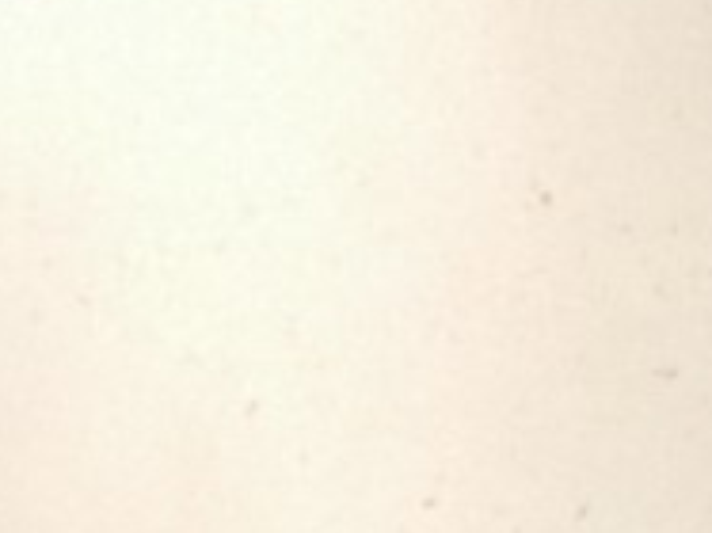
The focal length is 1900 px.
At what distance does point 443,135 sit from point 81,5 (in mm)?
103

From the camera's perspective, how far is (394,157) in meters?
0.509

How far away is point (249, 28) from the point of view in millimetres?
496

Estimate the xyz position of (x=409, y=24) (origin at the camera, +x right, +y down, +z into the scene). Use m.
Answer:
(0.014, -0.064, 0.511)

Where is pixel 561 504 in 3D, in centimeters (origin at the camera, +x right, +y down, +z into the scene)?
(5.6, 6.5, 52.5)

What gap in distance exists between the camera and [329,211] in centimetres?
50.3

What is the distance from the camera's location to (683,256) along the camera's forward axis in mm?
539

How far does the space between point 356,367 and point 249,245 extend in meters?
0.044

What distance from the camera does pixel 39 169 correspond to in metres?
0.476

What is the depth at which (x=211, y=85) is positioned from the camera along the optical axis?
1.614ft

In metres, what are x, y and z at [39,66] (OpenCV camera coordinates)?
(-0.079, -0.050, 0.476)

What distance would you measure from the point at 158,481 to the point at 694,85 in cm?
18.6

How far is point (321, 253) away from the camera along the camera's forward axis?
1.646 ft

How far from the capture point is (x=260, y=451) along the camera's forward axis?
0.495m

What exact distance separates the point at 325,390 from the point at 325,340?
1.3cm

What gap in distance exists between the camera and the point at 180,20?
48.9 centimetres

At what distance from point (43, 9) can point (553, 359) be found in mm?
167
